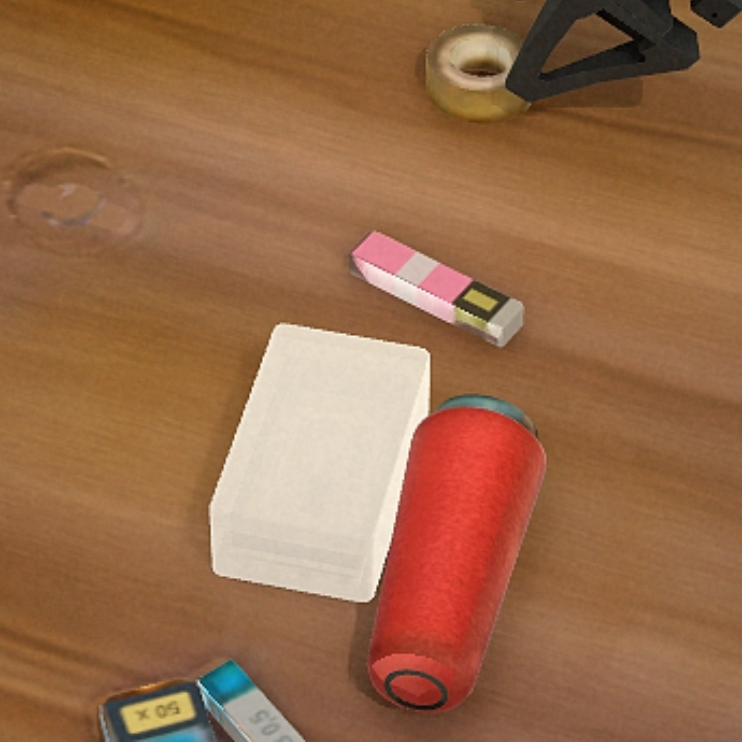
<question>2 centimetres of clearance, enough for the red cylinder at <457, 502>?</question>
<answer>no</answer>
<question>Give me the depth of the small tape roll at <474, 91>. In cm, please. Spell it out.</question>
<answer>one hundred thirty-seven centimetres</answer>
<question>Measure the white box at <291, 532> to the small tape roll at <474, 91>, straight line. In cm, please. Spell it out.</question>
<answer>twenty-six centimetres</answer>
